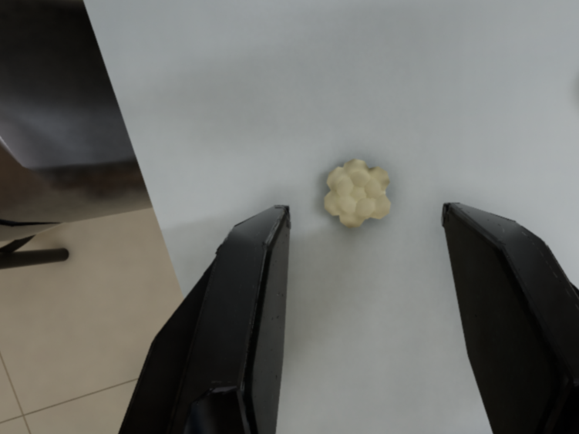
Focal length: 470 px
Forward distance along the gripper's pointing direction, fingertips to point (52, 13)? Round it.
In the pointing direction, the distance still to close between the jaws and point (52, 13) is 11 cm.

How far is the fingertip position from point (10, 30)? Round it.
Measured at the fingertips, my distance to point (10, 30) is 15 cm.

How far must I translate sideways so my jaws align with point (52, 13)? Round it.
Centering the tool tip on point (52, 13) calls for a sideways translation of 11 cm left.

Horizontal alignment with point (42, 146) requires moving which way, left or right?
In the photo, point (42, 146) is found to the left of the gripper.

